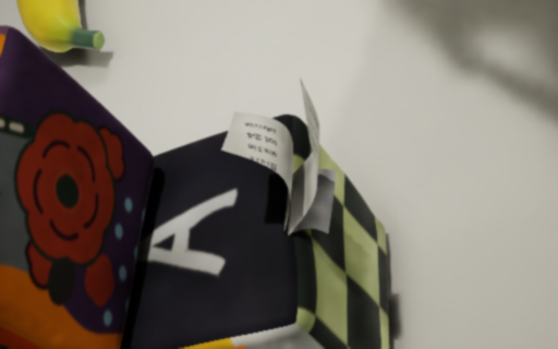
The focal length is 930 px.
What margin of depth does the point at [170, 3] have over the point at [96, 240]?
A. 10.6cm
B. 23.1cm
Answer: B
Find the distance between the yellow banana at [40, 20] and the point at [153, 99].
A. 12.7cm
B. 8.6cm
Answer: B
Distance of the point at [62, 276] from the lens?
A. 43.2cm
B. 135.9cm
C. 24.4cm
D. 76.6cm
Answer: C
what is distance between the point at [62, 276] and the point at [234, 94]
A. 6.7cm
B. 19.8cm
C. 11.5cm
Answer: B
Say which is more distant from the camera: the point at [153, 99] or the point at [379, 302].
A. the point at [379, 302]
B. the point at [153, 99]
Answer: B
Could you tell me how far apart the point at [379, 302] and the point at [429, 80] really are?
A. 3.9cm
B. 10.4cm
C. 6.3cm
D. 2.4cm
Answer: B
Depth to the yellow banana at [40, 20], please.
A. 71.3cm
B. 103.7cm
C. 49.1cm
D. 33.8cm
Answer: C
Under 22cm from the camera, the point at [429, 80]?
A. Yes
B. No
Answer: B
